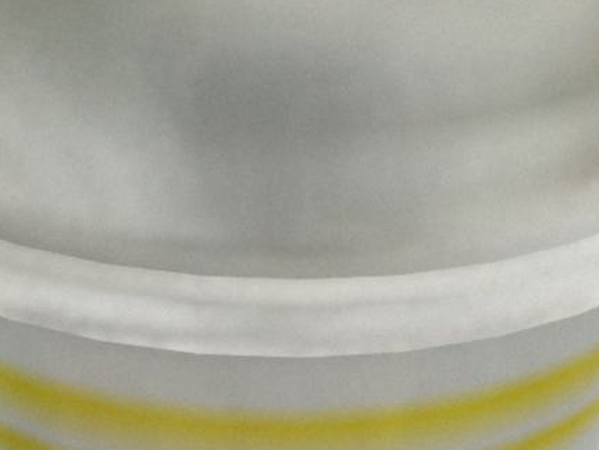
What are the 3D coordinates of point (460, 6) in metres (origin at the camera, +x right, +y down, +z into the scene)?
(0.007, -0.010, 0.033)

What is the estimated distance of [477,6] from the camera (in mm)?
33

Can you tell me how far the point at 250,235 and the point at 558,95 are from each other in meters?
0.016

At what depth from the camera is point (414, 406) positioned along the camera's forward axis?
1.38 inches

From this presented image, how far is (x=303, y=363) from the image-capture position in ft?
0.106

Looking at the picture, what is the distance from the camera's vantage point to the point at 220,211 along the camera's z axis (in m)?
0.033

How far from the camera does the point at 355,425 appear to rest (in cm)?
3.5

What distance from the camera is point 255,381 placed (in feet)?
0.108

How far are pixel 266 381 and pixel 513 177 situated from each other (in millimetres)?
15

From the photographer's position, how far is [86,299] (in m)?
0.030

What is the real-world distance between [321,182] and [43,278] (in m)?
0.012

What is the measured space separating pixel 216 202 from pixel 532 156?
0.60 inches

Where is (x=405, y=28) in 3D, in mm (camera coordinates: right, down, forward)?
(5, -8, 32)

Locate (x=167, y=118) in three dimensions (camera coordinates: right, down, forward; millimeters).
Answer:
(-6, -5, 32)

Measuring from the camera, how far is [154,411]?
0.114 feet

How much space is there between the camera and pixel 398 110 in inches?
1.28

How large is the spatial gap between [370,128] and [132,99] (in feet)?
0.034
